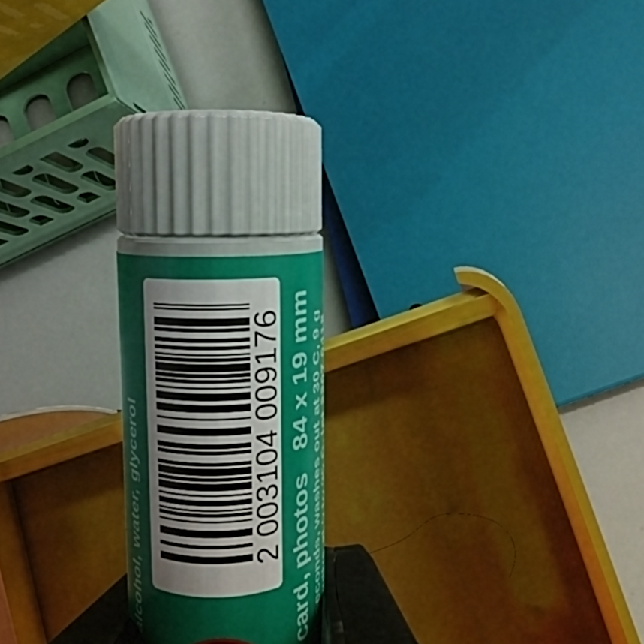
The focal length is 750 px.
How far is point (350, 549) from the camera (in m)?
0.088
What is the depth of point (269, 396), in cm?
6.4
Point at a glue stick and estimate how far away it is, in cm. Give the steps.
Location: (225, 240)
Opposite edges: (120, 394), (323, 390)
Apparent size = sqrt((323 - 120)**2 + (394 - 390)**2) = 203 px
Real size ~ 1.8 cm
Depth = focal length * real size / apparent size = 750 * 1.8 / 203 = 6.7 cm
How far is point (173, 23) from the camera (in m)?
0.350
